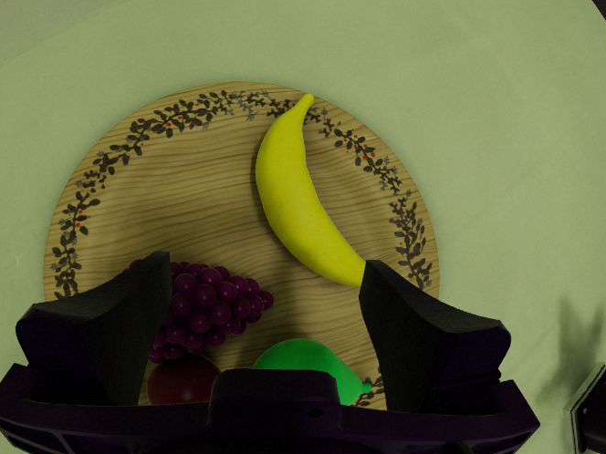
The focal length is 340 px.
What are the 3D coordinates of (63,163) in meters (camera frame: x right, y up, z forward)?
(-0.195, 0.048, 0.227)

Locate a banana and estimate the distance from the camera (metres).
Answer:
(292,212), 0.214 metres

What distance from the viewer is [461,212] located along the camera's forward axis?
0.959 ft

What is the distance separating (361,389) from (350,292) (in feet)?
0.25

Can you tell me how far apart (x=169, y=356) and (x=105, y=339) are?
4.88 inches

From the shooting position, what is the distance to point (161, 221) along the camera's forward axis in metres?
0.24

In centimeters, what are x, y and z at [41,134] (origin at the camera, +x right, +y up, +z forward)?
(-22.3, 7.5, 22.4)

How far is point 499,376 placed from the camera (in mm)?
85

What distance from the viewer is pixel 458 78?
311 millimetres

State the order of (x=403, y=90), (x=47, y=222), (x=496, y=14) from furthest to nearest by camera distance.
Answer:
(x=496, y=14), (x=403, y=90), (x=47, y=222)

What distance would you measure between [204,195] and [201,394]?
14.0cm

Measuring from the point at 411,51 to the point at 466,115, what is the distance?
0.280ft

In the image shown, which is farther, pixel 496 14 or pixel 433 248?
pixel 496 14

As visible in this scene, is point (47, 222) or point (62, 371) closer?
point (62, 371)

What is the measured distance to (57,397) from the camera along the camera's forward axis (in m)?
0.07

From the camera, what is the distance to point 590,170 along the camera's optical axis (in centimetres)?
34.8

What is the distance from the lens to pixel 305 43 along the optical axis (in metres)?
0.28

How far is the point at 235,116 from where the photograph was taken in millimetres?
246
